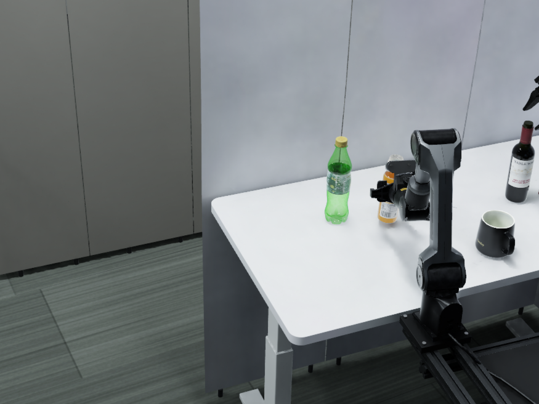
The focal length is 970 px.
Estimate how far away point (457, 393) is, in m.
2.004
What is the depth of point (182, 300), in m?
3.414
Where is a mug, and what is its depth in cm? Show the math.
Location: (498, 233)
Opposite edges: (494, 210), (494, 258)
Apparent size = 258 - 210 = 48 px
Actual size: about 12.3 cm
Depth = focal length * actual size / apparent size = 970 * 12.3 / 48 = 248.6 cm
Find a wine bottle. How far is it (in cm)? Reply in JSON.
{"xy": [522, 180], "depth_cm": 261.5}
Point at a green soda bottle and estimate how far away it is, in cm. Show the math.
Location: (337, 202)
Opposite edges: (326, 183), (350, 185)
Apparent size = sqrt((350 - 326)^2 + (185 - 183)^2) = 24 px
Actual size: about 6.2 cm
Depth = focal length * actual size / apparent size = 970 * 6.2 / 24 = 250.6 cm
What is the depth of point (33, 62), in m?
3.106
